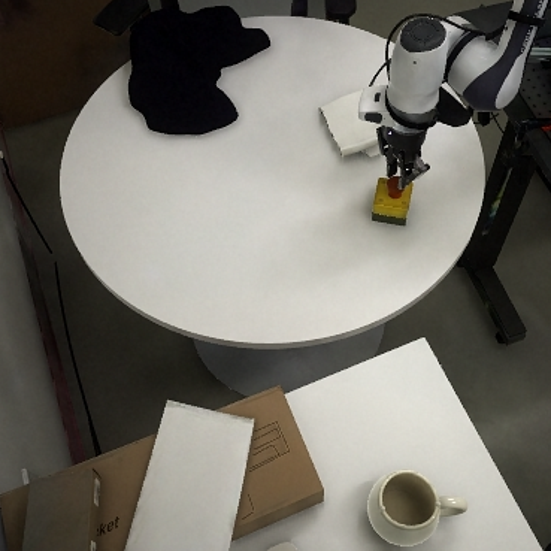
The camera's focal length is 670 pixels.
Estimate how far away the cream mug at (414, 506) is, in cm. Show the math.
True span: about 11.3 cm
Edges: (394, 544), (429, 481)
Apparent span = sqrt((429 - 394)^2 + (544 - 481)^2) = 72 px
Distance = focal length * true span / apparent span = 670 * 11.3 / 72 = 105.2 cm
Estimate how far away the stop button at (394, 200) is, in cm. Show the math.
True span: about 6.9 cm
Edges: (375, 196), (408, 203)
Apparent span = sqrt((408 - 375)^2 + (203 - 196)^2) = 34 px
Distance = focal length * true span / apparent span = 670 * 6.9 / 34 = 136.0 cm
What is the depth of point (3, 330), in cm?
156.0
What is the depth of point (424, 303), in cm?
213.4
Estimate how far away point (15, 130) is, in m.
2.445
